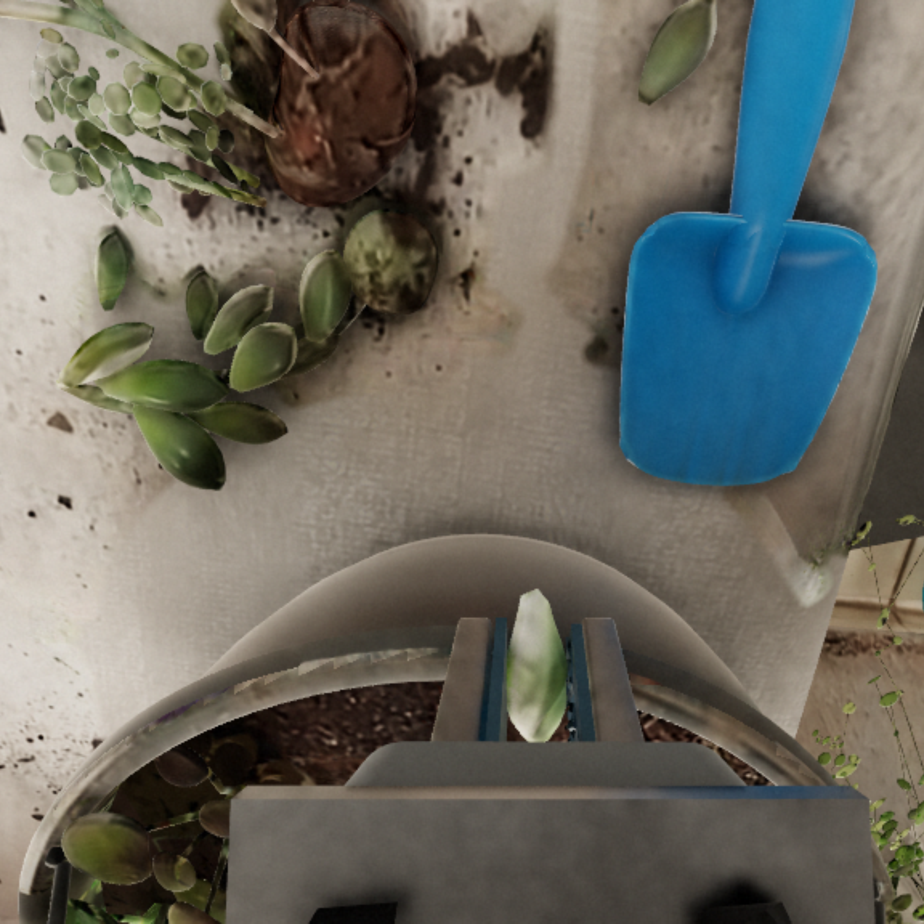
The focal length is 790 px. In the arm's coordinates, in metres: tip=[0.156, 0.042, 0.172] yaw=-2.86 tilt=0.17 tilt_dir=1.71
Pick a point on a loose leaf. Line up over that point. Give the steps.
Loose leaf: at (685, 42)
Going straight down, the gripper lands at: (544, 395)
Gap right in the picture ≈ 0.037 m
Gap up in the picture ≈ 0.108 m
Picture right, in the arm's axes = (cos(yaw), sin(yaw)) = (cos(-2.86), sin(-2.86)) = (-0.961, -0.278)
Picture up, in the arm's axes = (-sin(yaw), cos(yaw)) = (0.278, -0.961)
Move = gap right × picture right + gap up × picture up = 0.037 × (-0.961, -0.278) + 0.108 × (0.278, -0.961) = (-0.006, -0.114) m
Target = tip + move = (0.156, 0.042) + (-0.006, -0.114) = (0.150, -0.072) m
Distance to move = √((-0.006)² + (-0.114)²) = 0.114 m
Lined up before the move (within 0.02 m)? 0.114 ≥ 0.02, so no
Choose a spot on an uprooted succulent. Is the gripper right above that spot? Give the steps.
Uprooted succulent: at (345, 116)
Going straight down, the gripper lands at: (544, 395)
Gap right in the picture ≈ -0.052 m
Gap up in the picture ≈ 0.090 m
Picture right, in the arm's axes = (cos(yaw), sin(yaw)) = (cos(-2.86), sin(-2.86)) = (-0.961, -0.278)
Picture up, in the arm's axes = (-sin(yaw), cos(yaw)) = (0.278, -0.961)
Move = gap right × picture right + gap up × picture up = -0.052 × (-0.961, -0.278) + 0.090 × (0.278, -0.961) = (0.075, -0.072) m
Target = tip + move = (0.156, 0.042) + (0.075, -0.072) = (0.231, -0.030) m
Distance to move = √(0.075² + (-0.072)²) = 0.104 m
Lined up (within 0.02 m)? 0.104 ≥ 0.02, so no
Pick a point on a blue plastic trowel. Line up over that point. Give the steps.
Blue plastic trowel: at (737, 313)
Going straight down, the gripper lands at: (544, 395)
Gap right in the picture ≈ 0.061 m
Gap up in the picture ≈ 0.031 m
Picture right, in the arm's axes = (cos(yaw), sin(yaw)) = (cos(-2.86), sin(-2.86)) = (-0.961, -0.278)
Picture up, in the arm's axes = (-sin(yaw), cos(yaw)) = (0.278, -0.961)
Move = gap right × picture right + gap up × picture up = 0.061 × (-0.961, -0.278) + 0.031 × (0.278, -0.961) = (-0.050, -0.047) m
Target = tip + move = (0.156, 0.042) + (-0.050, -0.047) = (0.106, -0.005) m
Distance to move = √((-0.050)² + (-0.047)²) = 0.069 m
Lined up before the move (within 0.02 m)? 0.069 ≥ 0.02, so no
